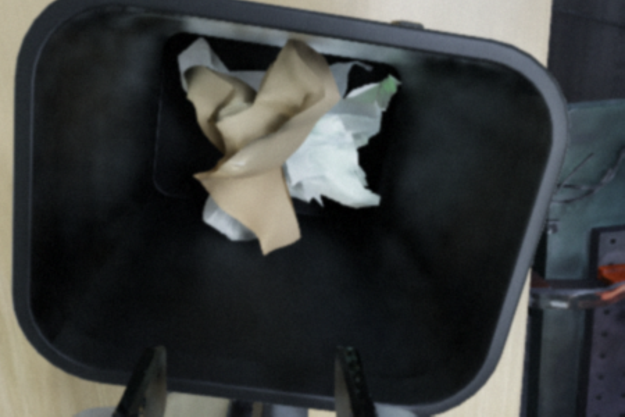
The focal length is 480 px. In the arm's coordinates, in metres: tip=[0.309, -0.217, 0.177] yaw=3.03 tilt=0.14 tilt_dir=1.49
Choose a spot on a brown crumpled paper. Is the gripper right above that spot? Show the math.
Brown crumpled paper: at (263, 145)
Going straight down, the gripper lands at: (257, 228)
Error right in the image ≈ 0.003 m
Error up in the image ≈ 0.053 m
Image right, in the arm's axes = (cos(yaw), sin(yaw)) = (cos(3.03), sin(3.03)) = (-0.994, 0.111)
Image up, in the arm's axes = (-sin(yaw), cos(yaw)) = (-0.111, -0.994)
Move = error right · image right + error up · image up = 0.003 · (-0.994, 0.111) + 0.053 · (-0.111, -0.994) = (-0.009, -0.052) m
Target = tip + move = (0.309, -0.217) + (-0.009, -0.052) = (0.300, -0.269) m
Distance to move = √((-0.009)² + (-0.052)²) = 0.053 m
Lined up (within 0.02 m)? 0.053 ≥ 0.02, so no
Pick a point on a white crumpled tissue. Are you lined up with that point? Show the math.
White crumpled tissue: at (329, 161)
Going straight down, the gripper lands at: (257, 228)
Error right in the image ≈ 0.040 m
Error up in the image ≈ 0.034 m
Image right, in the arm's axes = (cos(yaw), sin(yaw)) = (cos(3.03), sin(3.03)) = (-0.994, 0.111)
Image up, in the arm's axes = (-sin(yaw), cos(yaw)) = (-0.111, -0.994)
Move = error right · image right + error up · image up = 0.040 · (-0.994, 0.111) + 0.034 · (-0.111, -0.994) = (-0.044, -0.029) m
Target = tip + move = (0.309, -0.217) + (-0.044, -0.029) = (0.265, -0.246) m
Distance to move = √((-0.044)² + (-0.029)²) = 0.053 m
Lined up (within 0.02 m)? 0.053 ≥ 0.02, so no
